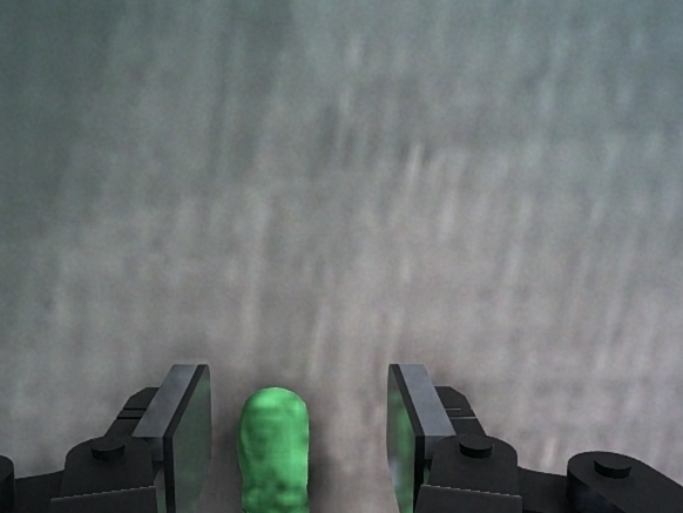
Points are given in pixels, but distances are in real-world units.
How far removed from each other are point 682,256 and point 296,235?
83mm

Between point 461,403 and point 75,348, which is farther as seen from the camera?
point 75,348

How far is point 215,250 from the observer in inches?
6.32

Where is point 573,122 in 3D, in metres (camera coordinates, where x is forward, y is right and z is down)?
(0.157, 0.048, -0.027)

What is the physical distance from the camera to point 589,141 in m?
0.158

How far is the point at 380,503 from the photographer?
0.569 ft

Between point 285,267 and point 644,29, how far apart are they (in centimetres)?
8.7

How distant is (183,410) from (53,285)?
0.052 meters

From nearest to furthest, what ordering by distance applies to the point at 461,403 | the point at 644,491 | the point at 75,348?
1. the point at 644,491
2. the point at 461,403
3. the point at 75,348

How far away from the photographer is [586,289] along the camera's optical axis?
16.5 cm

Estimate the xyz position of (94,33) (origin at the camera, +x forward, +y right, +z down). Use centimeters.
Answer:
(15.1, -4.9, -4.4)

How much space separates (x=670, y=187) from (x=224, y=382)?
10.4 cm

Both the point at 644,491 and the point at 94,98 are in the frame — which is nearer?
the point at 644,491

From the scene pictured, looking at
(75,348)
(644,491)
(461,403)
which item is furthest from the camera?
(75,348)

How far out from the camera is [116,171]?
0.514 ft

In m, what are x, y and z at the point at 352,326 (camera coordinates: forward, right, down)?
(0.165, 0.002, 0.015)

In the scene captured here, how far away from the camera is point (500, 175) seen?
15.9 cm

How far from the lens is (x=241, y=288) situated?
0.533 ft

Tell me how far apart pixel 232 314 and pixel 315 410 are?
0.093 ft

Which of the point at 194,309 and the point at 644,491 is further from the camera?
the point at 194,309

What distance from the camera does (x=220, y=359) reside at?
0.165 m

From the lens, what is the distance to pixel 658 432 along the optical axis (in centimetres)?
17.2

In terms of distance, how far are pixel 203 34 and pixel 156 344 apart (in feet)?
0.216
